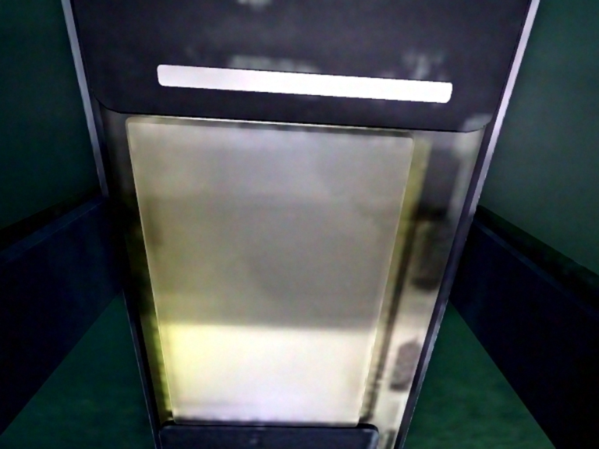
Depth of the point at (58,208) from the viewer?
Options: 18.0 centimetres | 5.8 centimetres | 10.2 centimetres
5.8 centimetres
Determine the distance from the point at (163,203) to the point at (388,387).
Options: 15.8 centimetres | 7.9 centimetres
7.9 centimetres
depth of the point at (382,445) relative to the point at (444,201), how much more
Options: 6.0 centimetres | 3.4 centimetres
3.4 centimetres
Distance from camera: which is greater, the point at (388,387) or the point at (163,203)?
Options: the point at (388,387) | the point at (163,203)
the point at (388,387)
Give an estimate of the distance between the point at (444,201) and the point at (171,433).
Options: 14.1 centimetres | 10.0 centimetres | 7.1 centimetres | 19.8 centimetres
10.0 centimetres
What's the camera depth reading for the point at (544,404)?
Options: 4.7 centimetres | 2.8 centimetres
4.7 centimetres
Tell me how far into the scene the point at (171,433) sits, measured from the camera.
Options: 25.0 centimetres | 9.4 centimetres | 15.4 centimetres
9.4 centimetres
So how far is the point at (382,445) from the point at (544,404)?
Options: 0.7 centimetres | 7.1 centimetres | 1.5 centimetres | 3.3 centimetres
7.1 centimetres
